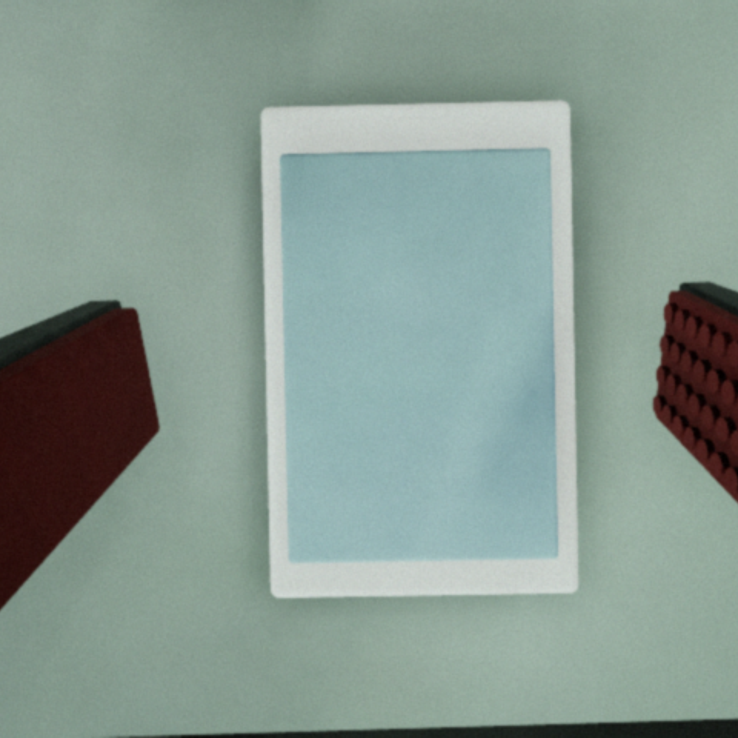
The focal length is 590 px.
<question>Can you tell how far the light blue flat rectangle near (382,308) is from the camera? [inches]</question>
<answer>4.8 inches</answer>
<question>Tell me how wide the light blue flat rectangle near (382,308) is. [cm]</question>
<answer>5.5 centimetres</answer>
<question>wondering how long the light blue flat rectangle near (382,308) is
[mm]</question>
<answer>84 millimetres</answer>
